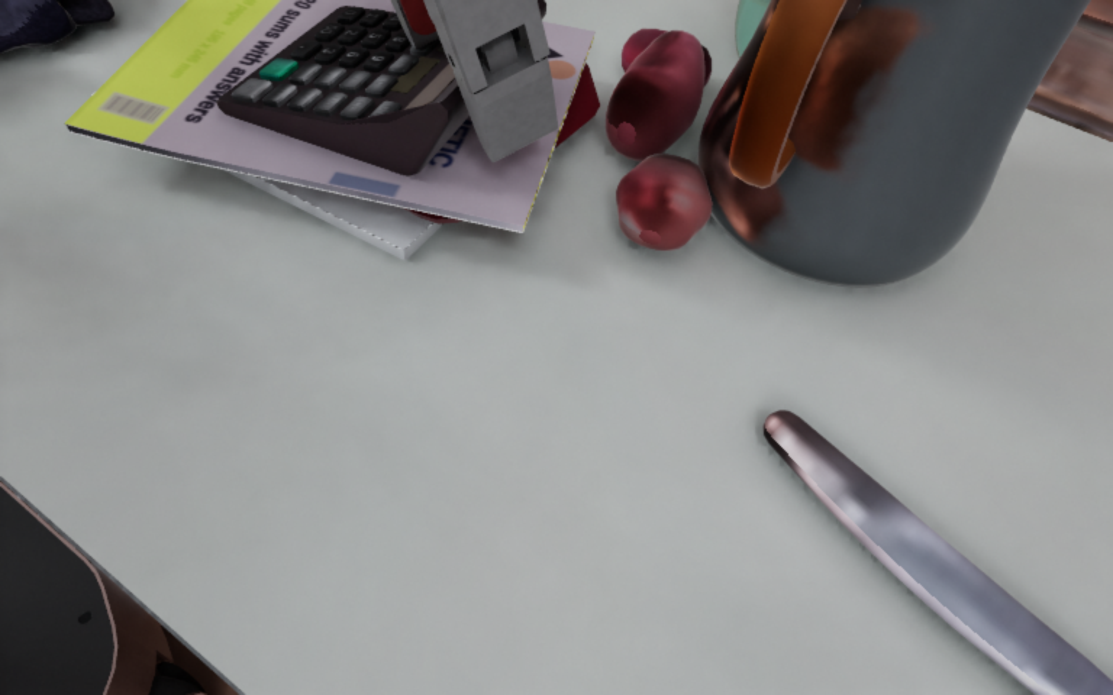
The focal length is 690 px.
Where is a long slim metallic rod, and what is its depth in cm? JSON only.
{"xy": [990, 605], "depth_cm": 25.2}
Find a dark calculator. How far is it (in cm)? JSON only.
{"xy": [355, 97], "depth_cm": 34.9}
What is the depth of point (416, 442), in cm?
29.5
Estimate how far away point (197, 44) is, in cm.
39.3
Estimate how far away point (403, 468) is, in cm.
28.7
